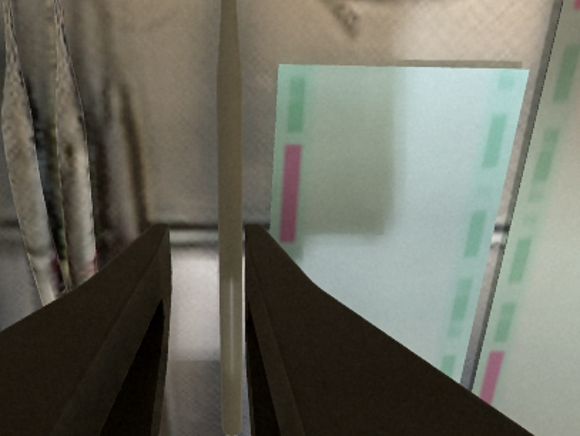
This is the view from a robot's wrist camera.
Q: Figure out the depth difference between point [6, 64] and the closer point [277, 346]
Answer in a sentence.
A: Point [6, 64] is 4.8 centimeters farther back.
Q: From this vantage point, how far off is the beige dental probe located at [234, 86]? Tell me briefly.
A: Depth: 11.5 centimeters.
Q: How far into the scene is the slender metal instrument located at [67, 100], counting from the camera? Answer in a sentence.
A: It's 11.2 centimeters away.
Q: Any idea how far the beige dental probe located at [234, 86] is from the slender metal instrument located at [67, 100]? Tell me briefly.
A: Best guess: 3.3 centimeters.
Q: distance from camera to point [339, 89]? Tell me briefly.
A: Roughly 12.0 centimeters.
Q: what is distance between point [277, 346] and point [451, 124]
Answer in a sentence.
A: It's about 7.9 centimeters.
Q: From the viewpoint of this shot, is point [241, 165] under 8.8 centimeters away? Yes or no?
A: no
